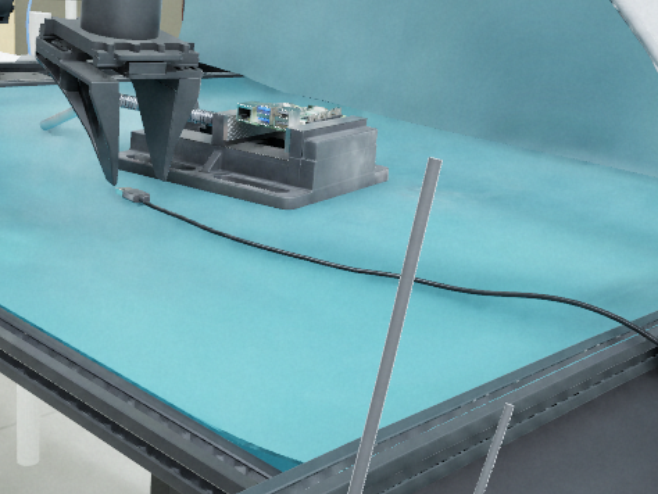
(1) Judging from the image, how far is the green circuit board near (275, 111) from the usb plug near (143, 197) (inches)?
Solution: 5.1in
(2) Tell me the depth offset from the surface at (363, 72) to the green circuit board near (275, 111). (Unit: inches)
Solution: -18.9in
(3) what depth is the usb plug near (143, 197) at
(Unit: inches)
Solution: 28.7in
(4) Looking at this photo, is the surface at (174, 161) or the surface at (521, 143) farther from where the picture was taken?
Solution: the surface at (521, 143)
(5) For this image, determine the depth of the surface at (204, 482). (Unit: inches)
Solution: 15.4in
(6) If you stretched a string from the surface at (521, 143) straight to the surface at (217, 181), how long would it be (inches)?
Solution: 17.3in
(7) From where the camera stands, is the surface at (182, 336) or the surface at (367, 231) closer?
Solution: the surface at (182, 336)
